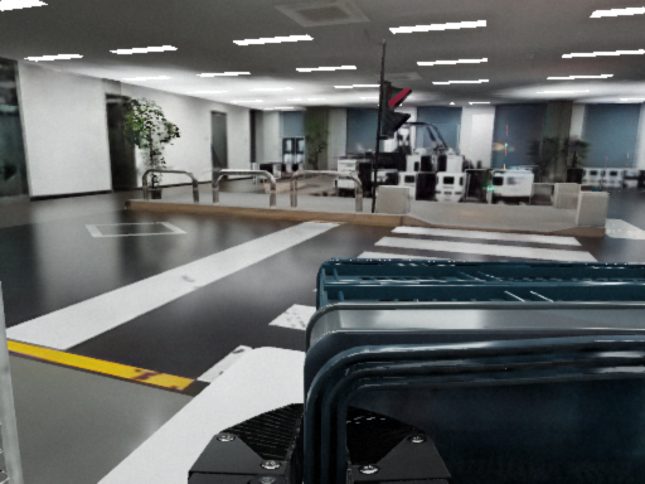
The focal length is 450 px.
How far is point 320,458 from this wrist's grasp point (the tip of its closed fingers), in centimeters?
5.3

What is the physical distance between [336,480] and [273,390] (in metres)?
0.430

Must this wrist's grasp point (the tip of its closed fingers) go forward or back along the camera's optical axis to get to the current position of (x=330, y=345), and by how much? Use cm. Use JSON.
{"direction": "back", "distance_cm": 4.3}

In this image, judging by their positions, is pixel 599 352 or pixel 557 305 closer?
pixel 599 352

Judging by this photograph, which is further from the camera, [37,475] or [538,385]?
[37,475]

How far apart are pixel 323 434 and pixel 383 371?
0.078ft

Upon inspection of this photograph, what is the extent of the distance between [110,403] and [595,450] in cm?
196.5

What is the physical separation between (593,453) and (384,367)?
0.854 ft

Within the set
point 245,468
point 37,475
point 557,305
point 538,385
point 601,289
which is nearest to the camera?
point 245,468

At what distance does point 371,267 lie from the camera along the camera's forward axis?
0.904ft

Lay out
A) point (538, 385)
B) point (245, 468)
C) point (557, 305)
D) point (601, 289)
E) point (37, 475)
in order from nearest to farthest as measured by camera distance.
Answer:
1. point (245, 468)
2. point (557, 305)
3. point (601, 289)
4. point (538, 385)
5. point (37, 475)

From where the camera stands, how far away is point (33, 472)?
147.0 cm

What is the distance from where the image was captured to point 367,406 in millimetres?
296

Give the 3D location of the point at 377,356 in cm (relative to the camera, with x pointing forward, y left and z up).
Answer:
(12.2, -1.5, -3.1)

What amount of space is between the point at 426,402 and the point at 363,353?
0.649ft

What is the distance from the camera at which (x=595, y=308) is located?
0.163 metres

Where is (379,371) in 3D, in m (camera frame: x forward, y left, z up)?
(0.122, -0.015, -0.035)

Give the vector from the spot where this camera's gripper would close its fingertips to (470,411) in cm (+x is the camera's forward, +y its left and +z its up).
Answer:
(11.8, -9.7, -3.3)

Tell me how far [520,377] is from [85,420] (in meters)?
2.006

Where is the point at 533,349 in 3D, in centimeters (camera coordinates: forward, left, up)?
(12.5, -5.8, -3.0)

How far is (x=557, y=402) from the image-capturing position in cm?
29.5

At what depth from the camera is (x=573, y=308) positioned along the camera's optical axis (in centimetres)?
16.3

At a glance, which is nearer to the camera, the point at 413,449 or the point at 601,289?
the point at 413,449

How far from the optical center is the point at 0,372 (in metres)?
0.791

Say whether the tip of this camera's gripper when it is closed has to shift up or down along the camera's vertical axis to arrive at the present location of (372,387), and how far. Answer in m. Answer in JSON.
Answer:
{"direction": "up", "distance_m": 0.038}

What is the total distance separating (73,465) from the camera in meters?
1.502

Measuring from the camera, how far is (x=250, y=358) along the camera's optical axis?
2.041ft
